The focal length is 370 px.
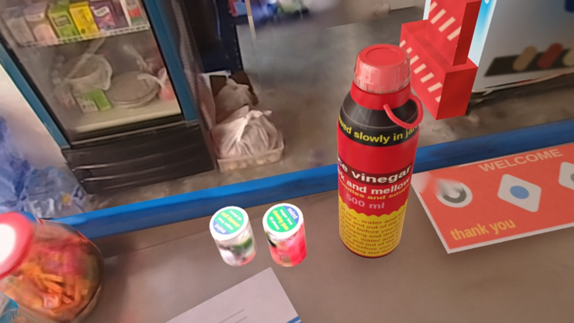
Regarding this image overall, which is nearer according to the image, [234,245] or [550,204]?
[234,245]

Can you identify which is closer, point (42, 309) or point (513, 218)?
point (42, 309)

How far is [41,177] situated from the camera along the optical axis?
1.499m

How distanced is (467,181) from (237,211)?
0.354 metres

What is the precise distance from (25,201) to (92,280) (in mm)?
1205

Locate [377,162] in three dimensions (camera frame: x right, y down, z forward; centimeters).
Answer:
(8.9, 0.1, 36.5)

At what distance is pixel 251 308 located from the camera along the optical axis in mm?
460

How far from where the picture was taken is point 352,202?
424 mm

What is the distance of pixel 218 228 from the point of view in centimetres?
47.0

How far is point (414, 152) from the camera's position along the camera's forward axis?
379mm

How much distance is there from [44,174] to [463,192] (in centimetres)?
158.2

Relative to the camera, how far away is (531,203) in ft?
1.733

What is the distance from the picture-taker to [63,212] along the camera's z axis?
1.484 metres

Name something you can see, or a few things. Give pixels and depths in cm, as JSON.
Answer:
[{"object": "red vinegar bottle", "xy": [370, 190], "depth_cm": 39.5}, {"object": "orange notice", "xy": [479, 201], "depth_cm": 54.1}, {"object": "chewing gum tub", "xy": [235, 249], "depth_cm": 47.8}, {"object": "red bottle cap", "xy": [392, 55], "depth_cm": 32.9}]

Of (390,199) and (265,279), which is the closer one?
(390,199)

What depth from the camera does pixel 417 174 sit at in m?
0.590

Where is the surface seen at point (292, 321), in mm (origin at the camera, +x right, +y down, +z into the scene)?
(6, 192, 443)
